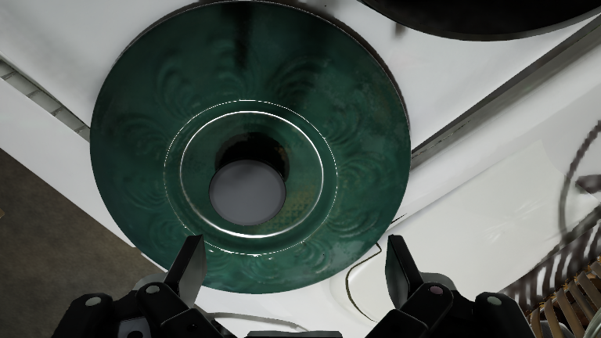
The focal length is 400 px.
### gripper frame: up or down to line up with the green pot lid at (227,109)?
Move up.

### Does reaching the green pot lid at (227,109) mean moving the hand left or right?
Left for the green pot lid at (227,109).

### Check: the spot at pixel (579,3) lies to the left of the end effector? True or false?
false

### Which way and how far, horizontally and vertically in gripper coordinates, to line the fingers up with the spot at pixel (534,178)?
It's 18.9 cm to the right and 1.9 cm down in the gripper's frame.

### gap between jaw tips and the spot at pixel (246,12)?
My estimate: 14.8 cm.

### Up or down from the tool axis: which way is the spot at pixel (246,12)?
It's up.

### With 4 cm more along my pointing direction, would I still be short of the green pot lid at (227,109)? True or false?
true

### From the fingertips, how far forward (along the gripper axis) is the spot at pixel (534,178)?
About 12.0 cm along the axis.

